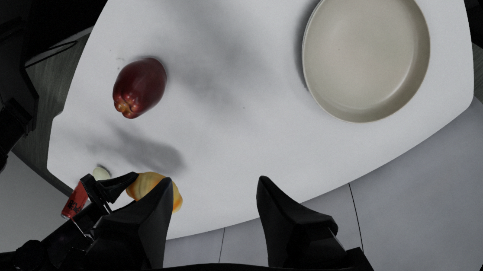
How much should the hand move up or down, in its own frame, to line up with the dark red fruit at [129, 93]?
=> Up 5.4 cm
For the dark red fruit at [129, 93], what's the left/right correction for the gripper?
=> Left 10.5 cm
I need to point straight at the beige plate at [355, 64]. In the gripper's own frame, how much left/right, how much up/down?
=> Right 19.4 cm, up 10.2 cm
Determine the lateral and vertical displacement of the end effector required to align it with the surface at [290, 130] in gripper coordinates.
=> Right 12.7 cm, down 1.9 cm
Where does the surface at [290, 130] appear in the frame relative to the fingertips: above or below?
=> Above
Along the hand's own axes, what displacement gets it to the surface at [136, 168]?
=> Left 19.0 cm, down 15.2 cm, forward 29.0 cm
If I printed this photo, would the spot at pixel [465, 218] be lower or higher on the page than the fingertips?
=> Lower
